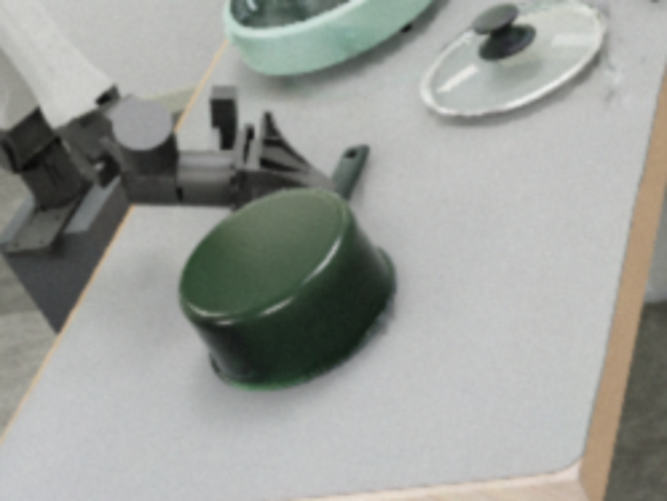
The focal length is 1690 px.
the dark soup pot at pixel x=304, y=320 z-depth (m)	1.4
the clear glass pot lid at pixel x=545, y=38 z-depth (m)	1.7
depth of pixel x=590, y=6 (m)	1.7
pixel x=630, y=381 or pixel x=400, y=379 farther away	pixel x=630, y=381
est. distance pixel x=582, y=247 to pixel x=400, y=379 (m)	0.2
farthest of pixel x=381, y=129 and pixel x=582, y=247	pixel x=381, y=129
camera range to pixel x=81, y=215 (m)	1.9
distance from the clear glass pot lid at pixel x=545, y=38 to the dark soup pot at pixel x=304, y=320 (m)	0.4
